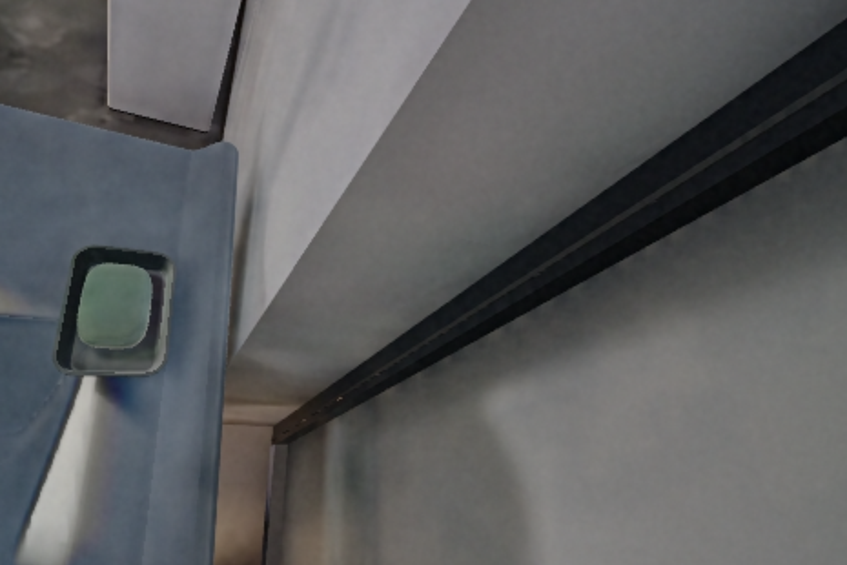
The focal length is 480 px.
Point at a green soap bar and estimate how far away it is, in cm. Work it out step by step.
Location: (108, 299)
Edges: (113, 264), (113, 347)
Size in pixels = 347 - 264 = 83 px
Real size ≈ 8.2 cm
Depth = focal length × real size / size in pixels = 480 × 8.2 / 83 = 47.4 cm
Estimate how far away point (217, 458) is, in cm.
41.8
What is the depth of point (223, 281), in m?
0.49
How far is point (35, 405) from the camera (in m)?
0.48
